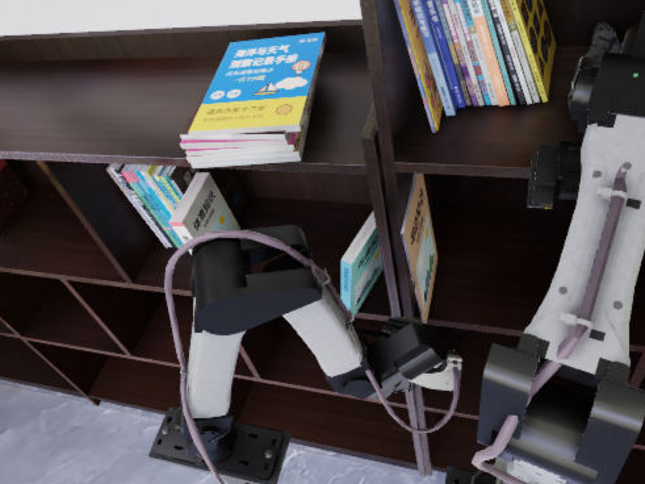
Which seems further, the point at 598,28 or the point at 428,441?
the point at 428,441

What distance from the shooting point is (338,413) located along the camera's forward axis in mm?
1778

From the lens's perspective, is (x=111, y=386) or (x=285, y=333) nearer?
(x=285, y=333)

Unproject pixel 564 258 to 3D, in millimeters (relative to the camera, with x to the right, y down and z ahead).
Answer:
(160, 11, 376)

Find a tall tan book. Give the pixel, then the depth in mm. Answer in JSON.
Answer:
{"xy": [427, 261], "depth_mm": 1028}

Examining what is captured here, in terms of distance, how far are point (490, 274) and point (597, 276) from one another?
0.748m

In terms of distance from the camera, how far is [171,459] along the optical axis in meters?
0.854

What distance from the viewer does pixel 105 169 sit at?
1.118 m

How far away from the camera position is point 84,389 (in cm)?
198.0

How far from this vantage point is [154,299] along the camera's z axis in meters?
1.653

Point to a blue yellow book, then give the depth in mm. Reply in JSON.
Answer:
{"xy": [247, 95], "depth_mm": 826}

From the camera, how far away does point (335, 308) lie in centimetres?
65.3

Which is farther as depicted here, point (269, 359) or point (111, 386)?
point (111, 386)

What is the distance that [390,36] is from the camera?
68.0 cm

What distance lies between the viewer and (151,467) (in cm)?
187.5

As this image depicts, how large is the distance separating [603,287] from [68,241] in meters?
1.289

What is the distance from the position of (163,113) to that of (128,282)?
44.5 centimetres

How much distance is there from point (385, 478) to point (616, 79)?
1548 millimetres

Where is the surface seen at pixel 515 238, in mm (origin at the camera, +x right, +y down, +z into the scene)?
(384, -7, 1126)
